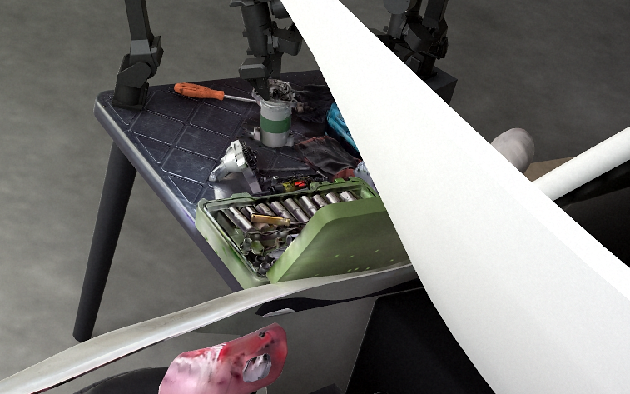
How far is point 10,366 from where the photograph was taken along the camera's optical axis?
3.513m

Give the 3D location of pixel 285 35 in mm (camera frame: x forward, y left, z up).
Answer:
(3161, 59, 329)

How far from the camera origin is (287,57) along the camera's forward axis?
4.940 m

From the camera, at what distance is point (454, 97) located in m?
5.001

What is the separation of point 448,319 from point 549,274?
3.338ft

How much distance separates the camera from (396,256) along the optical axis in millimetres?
2891

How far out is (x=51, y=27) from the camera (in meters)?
4.777

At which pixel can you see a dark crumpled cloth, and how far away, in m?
(315, 155), 3.265 m

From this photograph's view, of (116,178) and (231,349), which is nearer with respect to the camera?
(231,349)

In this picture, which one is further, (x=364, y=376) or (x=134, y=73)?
(x=134, y=73)

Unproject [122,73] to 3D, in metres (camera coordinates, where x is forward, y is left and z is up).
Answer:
(3.203, 0.397, 0.255)

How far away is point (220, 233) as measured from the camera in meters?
2.888

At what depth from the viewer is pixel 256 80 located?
3166 mm

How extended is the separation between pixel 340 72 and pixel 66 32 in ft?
10.272

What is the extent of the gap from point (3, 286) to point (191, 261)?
19.59 inches

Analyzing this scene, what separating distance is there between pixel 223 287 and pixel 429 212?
6.606ft

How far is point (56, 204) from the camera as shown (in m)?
4.053

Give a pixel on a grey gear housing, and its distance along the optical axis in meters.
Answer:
(246, 162), 3.068 meters

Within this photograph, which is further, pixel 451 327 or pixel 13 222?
pixel 13 222

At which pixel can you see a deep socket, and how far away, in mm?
(295,211), 3012 mm

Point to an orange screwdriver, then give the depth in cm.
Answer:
(220, 95), 337.8 cm
